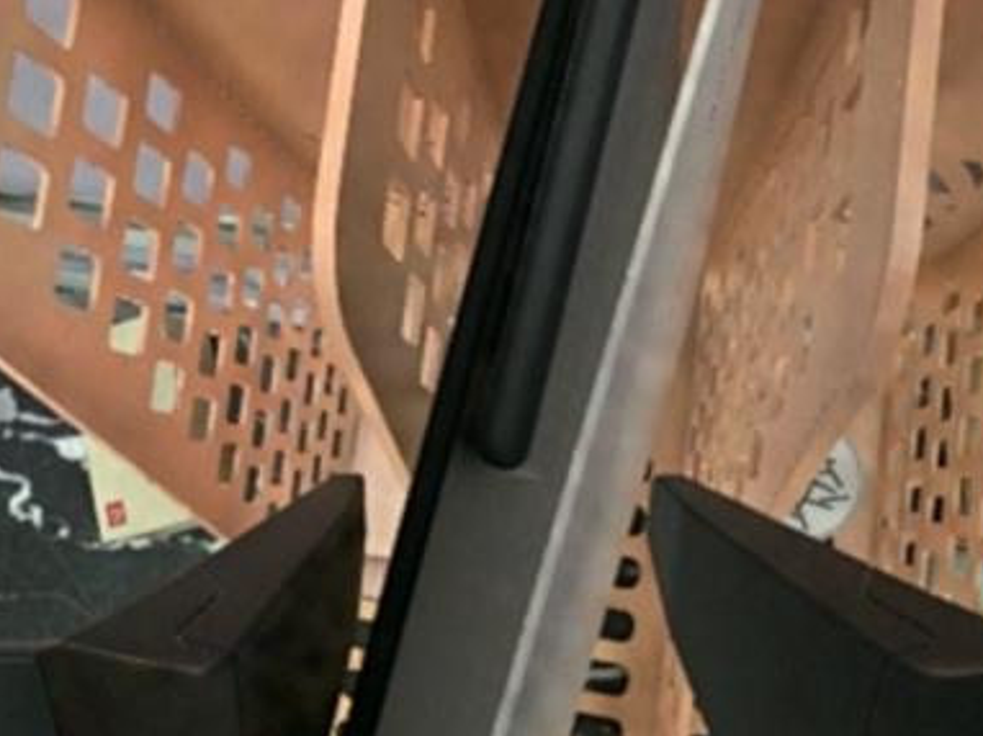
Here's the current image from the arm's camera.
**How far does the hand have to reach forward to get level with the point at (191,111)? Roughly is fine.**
6 inches

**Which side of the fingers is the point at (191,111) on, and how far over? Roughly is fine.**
left 3 inches

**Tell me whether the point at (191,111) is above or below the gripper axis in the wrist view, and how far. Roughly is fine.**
up 2 inches

